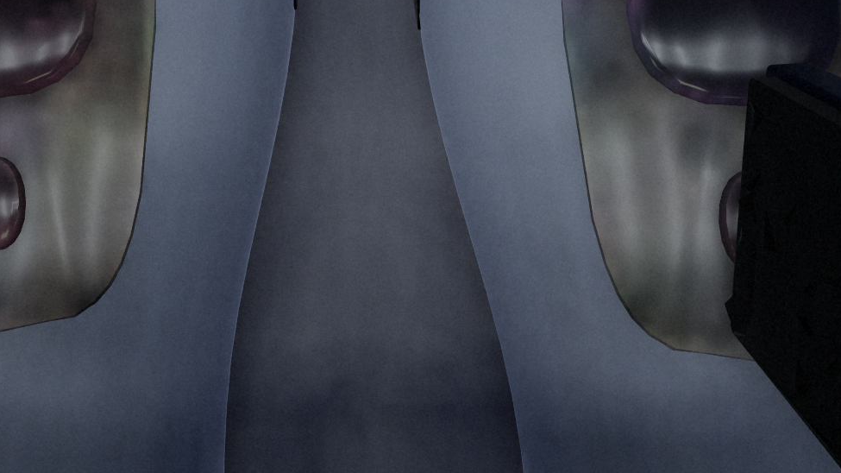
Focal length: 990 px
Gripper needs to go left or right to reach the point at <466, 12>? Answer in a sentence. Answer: I'd say right.
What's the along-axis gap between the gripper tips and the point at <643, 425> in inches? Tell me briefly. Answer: Approx. 0.5 inches.
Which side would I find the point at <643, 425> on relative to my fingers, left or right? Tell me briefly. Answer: Going by the photo, right.
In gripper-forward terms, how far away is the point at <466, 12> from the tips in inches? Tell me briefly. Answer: 1.5 inches or so.
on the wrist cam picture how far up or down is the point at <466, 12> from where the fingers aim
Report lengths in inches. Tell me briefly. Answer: Just 0.6 inches up.
